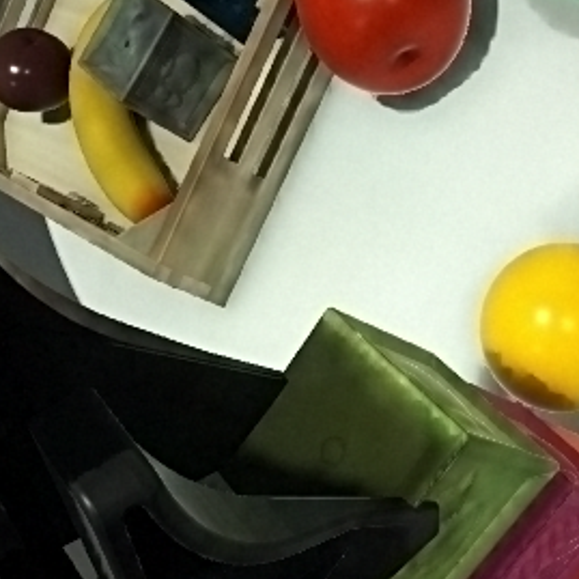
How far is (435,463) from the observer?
0.209 metres

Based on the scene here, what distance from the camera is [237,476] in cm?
24.6

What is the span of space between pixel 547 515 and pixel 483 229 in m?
0.191

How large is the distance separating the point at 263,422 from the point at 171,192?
328 mm

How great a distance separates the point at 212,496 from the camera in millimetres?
162

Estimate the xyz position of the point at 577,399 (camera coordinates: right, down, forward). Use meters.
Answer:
(0.103, 0.039, 0.337)

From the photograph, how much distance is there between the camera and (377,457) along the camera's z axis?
0.222 m

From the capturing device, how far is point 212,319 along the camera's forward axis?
20.25 inches

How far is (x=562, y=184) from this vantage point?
1.329 ft

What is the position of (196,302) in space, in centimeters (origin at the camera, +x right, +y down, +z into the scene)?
(-5.0, 0.8, 52.6)

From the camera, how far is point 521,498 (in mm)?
245

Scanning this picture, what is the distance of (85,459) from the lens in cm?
12.5
